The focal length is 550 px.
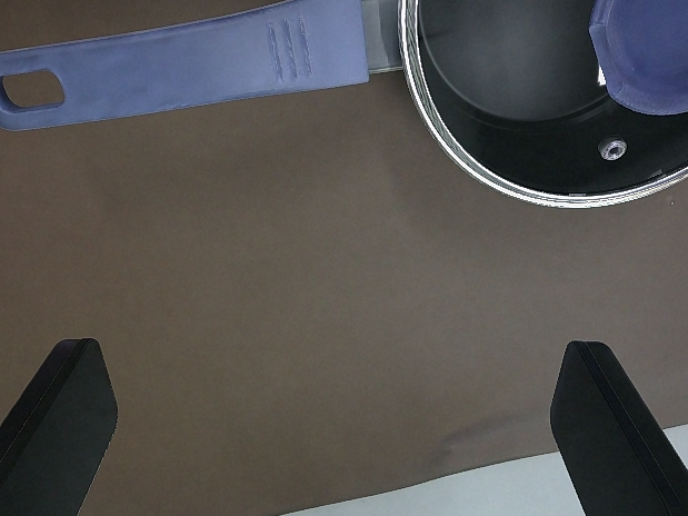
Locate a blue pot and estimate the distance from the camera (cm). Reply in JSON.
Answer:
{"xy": [119, 70], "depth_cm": 21.4}

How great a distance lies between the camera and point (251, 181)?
340mm

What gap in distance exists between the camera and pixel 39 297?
38.0 cm

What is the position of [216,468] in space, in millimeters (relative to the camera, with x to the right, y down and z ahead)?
(-110, 181, 469)

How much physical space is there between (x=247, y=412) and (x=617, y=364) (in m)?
0.381

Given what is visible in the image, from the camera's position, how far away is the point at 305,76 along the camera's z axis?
0.230m

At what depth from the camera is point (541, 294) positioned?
38.4cm

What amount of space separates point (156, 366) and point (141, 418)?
0.190 feet

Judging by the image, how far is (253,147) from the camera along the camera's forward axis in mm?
329

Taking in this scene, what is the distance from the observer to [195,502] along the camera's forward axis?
491 millimetres

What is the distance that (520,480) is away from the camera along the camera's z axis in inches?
19.08

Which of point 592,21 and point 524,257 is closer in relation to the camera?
point 592,21

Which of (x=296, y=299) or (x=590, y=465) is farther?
(x=296, y=299)

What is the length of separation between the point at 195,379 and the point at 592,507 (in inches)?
14.50

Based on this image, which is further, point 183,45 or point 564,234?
point 564,234

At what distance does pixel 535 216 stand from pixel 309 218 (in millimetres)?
145

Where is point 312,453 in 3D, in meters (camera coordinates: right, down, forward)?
(-0.026, 0.164, 0.461)

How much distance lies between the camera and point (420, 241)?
1.188 feet
